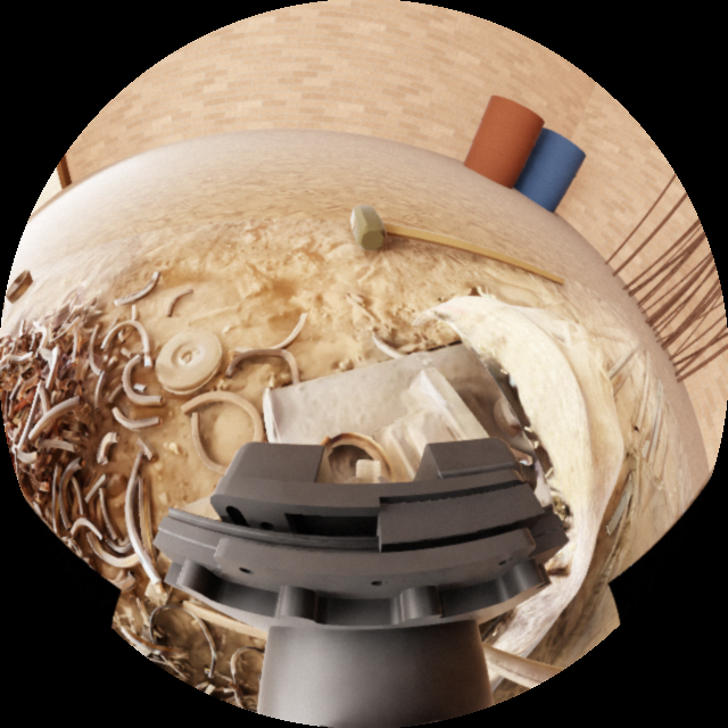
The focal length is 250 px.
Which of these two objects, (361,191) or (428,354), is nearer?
(428,354)

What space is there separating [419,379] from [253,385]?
18.2 centimetres

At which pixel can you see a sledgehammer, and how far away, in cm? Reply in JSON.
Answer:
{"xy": [365, 238], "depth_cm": 41.9}

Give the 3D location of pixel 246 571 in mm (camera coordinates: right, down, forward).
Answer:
(-18, 32, 27)

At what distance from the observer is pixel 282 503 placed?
35 millimetres

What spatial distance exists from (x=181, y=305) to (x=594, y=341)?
548mm

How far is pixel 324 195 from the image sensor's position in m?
0.596

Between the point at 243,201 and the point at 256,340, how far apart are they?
47.8cm

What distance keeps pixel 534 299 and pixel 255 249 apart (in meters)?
0.642

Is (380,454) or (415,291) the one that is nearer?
(380,454)

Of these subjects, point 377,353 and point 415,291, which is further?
point 415,291

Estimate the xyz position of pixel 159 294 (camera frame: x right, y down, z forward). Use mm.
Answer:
(-344, -118, 315)

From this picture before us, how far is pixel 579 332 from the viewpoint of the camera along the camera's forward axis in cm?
20.8

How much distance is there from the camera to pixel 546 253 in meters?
0.805

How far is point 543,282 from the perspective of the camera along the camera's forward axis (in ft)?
1.963

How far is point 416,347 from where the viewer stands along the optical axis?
36.6 centimetres

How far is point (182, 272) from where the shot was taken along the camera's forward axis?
361 mm

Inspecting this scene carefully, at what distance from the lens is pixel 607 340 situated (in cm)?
54.3
